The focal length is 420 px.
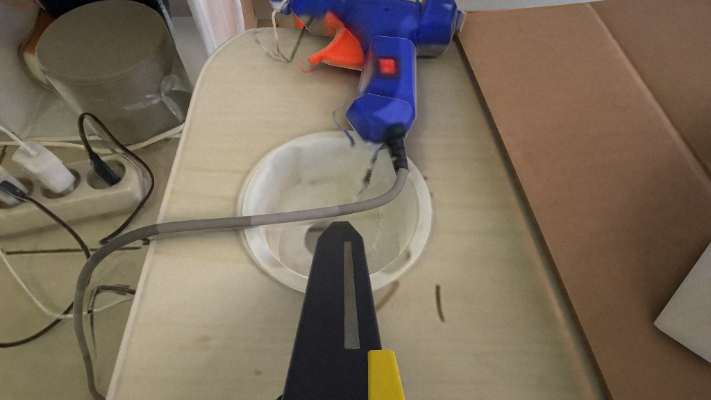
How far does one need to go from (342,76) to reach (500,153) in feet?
0.298

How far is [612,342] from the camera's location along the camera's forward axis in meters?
0.155

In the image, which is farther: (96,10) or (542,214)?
(96,10)

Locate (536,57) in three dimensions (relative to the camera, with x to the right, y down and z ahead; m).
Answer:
(0.097, -0.076, 0.226)

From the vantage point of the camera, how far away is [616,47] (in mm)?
229

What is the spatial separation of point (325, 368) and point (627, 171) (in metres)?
0.170

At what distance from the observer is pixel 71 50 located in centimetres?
42.0

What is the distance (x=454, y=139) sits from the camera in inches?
8.10

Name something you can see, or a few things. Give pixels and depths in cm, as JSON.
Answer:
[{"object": "grey glue gun cord", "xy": [78, 289], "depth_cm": 20.5}, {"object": "blue glue gun", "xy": [362, 45], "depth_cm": 21.5}]

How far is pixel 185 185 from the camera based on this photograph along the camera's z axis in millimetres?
191

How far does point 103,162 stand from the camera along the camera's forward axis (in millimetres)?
403

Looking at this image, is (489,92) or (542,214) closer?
(542,214)

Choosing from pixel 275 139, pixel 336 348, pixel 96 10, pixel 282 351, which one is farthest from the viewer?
pixel 96 10

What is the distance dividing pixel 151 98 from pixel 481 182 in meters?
0.382

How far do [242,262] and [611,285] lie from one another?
147 millimetres

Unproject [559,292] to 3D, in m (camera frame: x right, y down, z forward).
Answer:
(0.081, 0.037, 0.169)

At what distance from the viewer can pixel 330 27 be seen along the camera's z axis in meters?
0.231

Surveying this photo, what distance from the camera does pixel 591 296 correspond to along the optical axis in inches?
6.41
